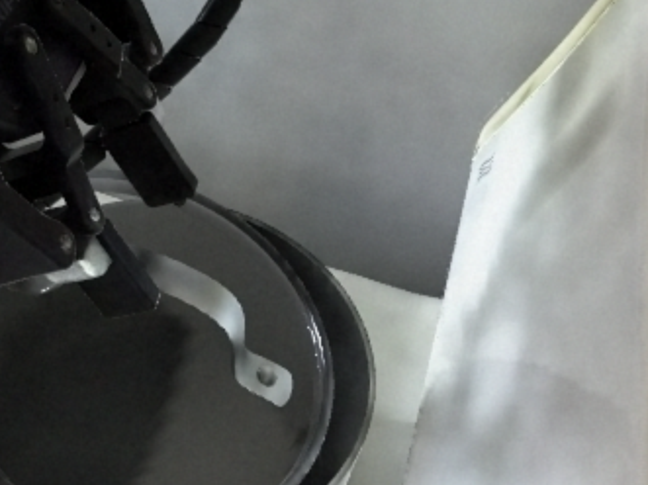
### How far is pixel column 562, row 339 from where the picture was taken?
Looks like 37.9 cm.

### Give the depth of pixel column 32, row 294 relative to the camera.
Roughly 45.6 cm from the viewpoint.

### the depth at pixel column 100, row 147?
Maybe 43.7 cm.

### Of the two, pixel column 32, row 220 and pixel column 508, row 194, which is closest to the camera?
pixel column 32, row 220

